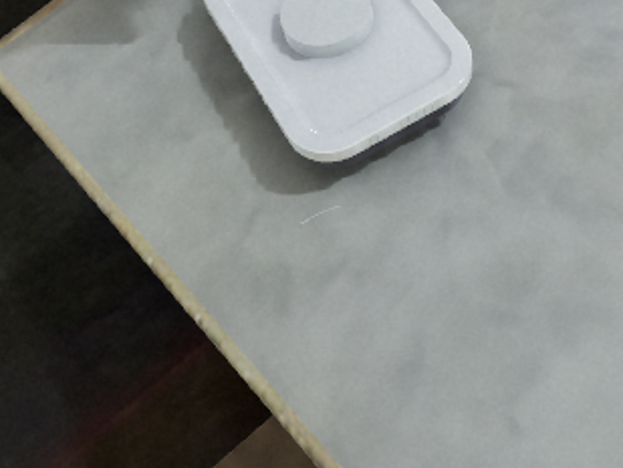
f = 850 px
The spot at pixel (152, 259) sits 452 millimeters from the camera.
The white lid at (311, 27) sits 447 millimeters from the camera.
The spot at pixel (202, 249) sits 449 millimeters from the camera.
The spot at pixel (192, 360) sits 1247 millimeters from the camera.
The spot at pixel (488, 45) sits 470 millimeters from the camera.
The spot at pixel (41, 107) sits 515 millimeters from the camera.
